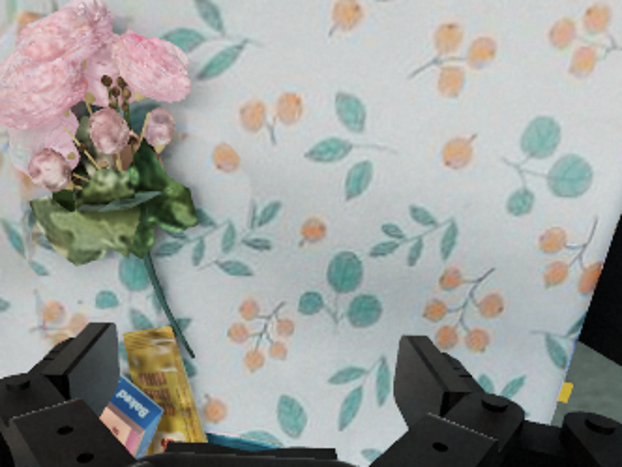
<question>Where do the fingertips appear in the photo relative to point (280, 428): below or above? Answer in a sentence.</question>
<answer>In the photo, the fingertips are above point (280, 428).</answer>
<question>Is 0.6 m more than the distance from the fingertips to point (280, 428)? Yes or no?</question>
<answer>yes</answer>
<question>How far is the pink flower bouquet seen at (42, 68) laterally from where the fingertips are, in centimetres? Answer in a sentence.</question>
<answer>Lining my fingers up with the pink flower bouquet seen at (42, 68) takes a sideways move of 14.0 cm to the left.</answer>
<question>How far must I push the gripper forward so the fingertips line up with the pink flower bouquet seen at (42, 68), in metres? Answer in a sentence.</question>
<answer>In the gripper's forward direction, the gap from the tips to the pink flower bouquet seen at (42, 68) measures 0.193 m.</answer>
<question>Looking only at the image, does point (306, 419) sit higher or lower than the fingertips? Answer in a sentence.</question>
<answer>Point (306, 419) is lower in the image.</answer>
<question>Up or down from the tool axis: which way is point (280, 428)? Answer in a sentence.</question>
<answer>To aim directly at point (280, 428), the end effector must shift, in its own frame, down.</answer>
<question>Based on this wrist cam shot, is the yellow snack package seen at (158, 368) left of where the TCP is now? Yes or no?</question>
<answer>yes</answer>
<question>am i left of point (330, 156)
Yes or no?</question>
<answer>yes</answer>
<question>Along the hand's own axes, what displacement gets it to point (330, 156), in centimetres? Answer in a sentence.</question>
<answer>In the end effector's own frame, reaching point (330, 156) takes a move of 5.4 cm to the right, 4.9 cm up and 27.3 cm forward.</answer>
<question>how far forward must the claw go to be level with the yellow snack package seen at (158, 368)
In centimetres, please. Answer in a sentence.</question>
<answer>The along-axis distance from the fingertips to the yellow snack package seen at (158, 368) works out to 25.1 cm.</answer>
